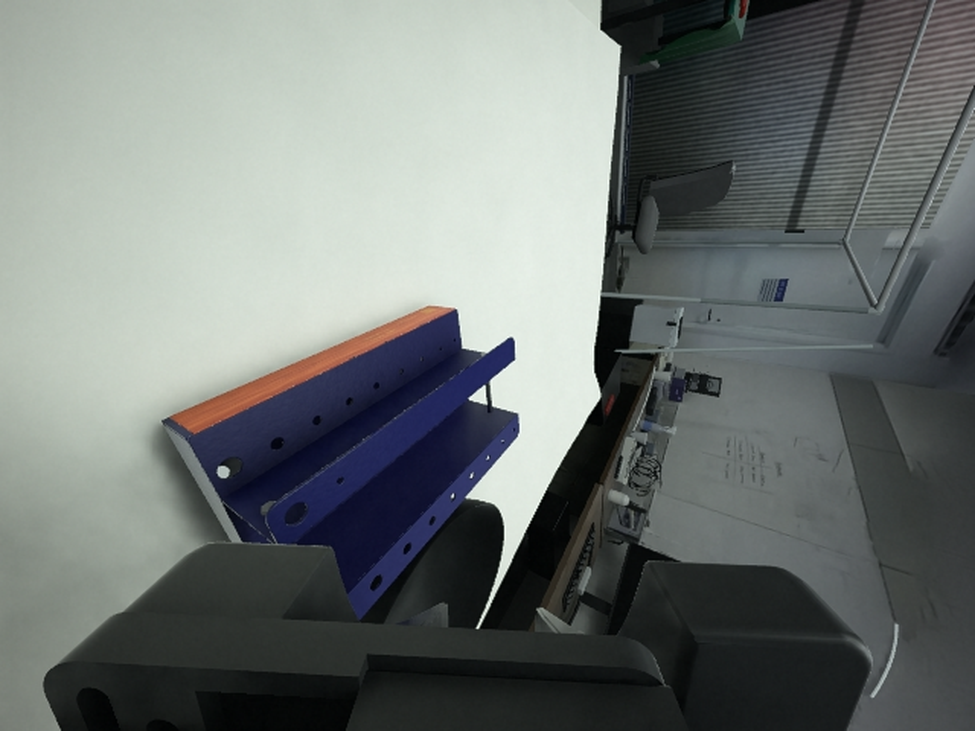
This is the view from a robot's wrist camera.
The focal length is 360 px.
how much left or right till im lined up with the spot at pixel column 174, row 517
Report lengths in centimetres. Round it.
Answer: left by 16
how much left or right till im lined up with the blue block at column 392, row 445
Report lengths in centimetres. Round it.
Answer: left by 5
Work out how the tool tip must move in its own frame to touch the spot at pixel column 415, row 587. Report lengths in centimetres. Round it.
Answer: left by 8; down by 16; forward by 16
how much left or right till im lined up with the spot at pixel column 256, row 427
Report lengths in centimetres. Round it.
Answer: left by 11
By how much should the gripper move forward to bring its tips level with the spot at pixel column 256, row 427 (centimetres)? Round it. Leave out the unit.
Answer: 4
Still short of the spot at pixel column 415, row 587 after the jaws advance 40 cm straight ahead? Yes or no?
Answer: No.
